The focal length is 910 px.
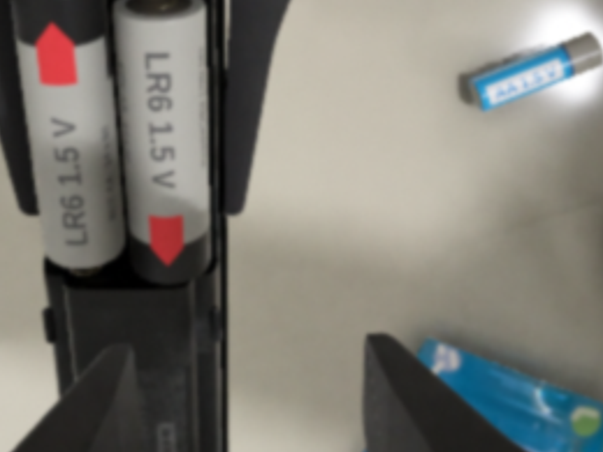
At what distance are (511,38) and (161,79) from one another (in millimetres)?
253

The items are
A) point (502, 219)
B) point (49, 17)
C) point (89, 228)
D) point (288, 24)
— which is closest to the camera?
point (49, 17)

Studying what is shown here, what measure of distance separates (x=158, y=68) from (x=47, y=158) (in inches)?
0.95

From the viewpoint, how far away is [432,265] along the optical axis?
1.255ft

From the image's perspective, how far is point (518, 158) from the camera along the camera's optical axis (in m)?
0.373

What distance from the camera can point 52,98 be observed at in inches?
5.30

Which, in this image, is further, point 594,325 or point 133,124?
point 594,325

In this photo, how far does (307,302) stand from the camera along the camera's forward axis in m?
0.383

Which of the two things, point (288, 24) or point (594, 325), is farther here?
point (594, 325)

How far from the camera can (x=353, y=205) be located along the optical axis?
373mm

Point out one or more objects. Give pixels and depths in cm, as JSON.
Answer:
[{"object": "gray battery", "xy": [154, 117], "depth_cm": 13.8}]

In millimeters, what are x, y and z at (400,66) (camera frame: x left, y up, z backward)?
(-39, 63, -360)

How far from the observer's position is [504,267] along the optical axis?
38.5 cm

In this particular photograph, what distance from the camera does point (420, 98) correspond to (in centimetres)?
36.4

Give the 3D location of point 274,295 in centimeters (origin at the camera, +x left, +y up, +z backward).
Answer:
(1.1, -2.8, -38.1)

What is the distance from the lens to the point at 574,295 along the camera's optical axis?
39.1 cm

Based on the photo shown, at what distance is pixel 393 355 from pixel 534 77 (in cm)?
26.8

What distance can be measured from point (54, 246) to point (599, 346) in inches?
11.83
